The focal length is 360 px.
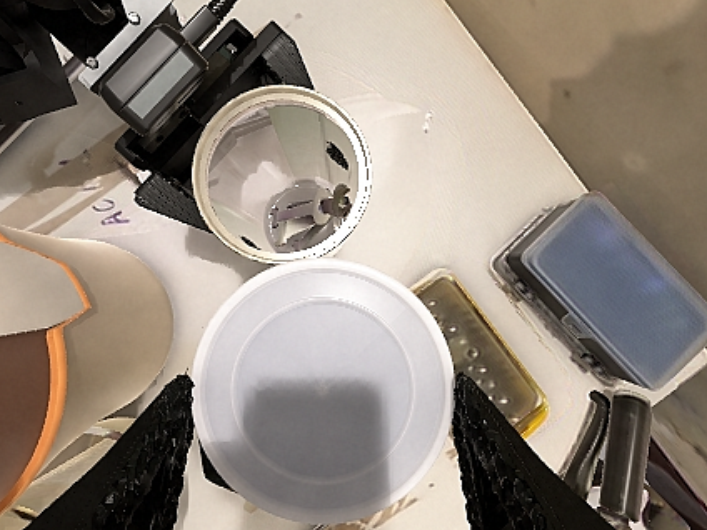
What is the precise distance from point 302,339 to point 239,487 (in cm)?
5.3

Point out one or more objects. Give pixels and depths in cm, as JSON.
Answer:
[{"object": "large cream cylinder", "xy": [22, 294], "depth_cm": 15.8}, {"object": "dark grey cylinder", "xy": [624, 447], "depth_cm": 32.5}, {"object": "white plastic lid", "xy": [280, 392], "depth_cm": 11.8}, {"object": "parts organizer box", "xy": [639, 307], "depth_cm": 31.9}]

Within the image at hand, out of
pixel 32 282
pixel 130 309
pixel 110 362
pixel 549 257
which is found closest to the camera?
pixel 32 282

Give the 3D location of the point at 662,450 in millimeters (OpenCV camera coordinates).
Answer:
(475, 289, 596)

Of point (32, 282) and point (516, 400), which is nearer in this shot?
point (32, 282)

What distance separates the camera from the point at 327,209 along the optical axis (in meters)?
0.261

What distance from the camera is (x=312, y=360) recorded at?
0.390ft

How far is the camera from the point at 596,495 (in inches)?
20.13

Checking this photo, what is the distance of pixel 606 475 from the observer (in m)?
0.327

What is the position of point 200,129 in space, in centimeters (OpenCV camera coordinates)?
(-9.6, -8.5, 21.6)

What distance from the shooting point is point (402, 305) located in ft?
0.399

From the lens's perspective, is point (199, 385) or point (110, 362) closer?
point (199, 385)

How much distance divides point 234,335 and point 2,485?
0.512 ft

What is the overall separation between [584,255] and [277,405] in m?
0.298

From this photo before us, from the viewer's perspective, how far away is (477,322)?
326mm

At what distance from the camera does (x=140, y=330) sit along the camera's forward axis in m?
0.276

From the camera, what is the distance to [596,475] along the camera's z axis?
0.635 m

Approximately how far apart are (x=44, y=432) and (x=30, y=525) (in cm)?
14.6
